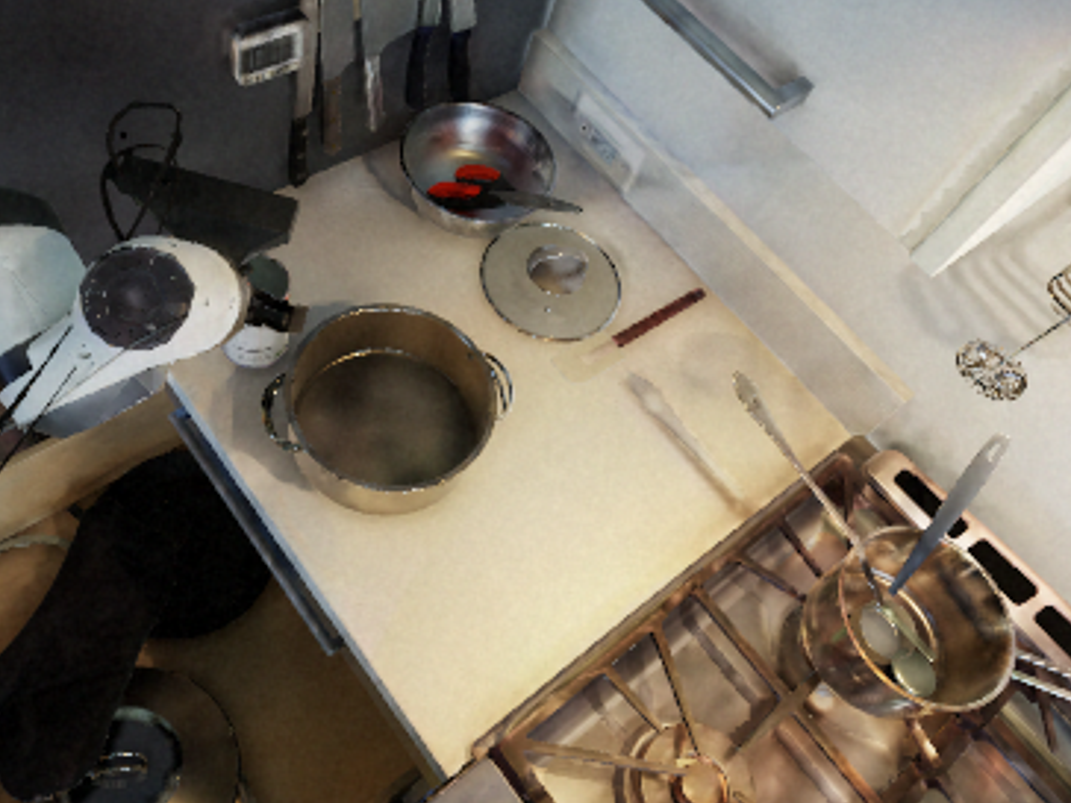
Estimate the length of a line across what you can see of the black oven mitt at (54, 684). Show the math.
Real span ≈ 35.1 cm
Endpoints: (0, 780), (144, 526)
Apparent span = √((144 − 0)² + (780 − 526)²) = 292 px
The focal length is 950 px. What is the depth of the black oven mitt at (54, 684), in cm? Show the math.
Distance = focal length × real span ÷ apparent span = 950 × 35.1 ÷ 292 = 114.2 cm
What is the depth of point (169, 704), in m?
1.241
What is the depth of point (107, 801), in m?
1.149
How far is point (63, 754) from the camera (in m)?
1.128
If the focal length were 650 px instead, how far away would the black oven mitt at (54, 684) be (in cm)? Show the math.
Distance = focal length × real span ÷ apparent span = 650 × 35.1 ÷ 292 = 78.1 cm
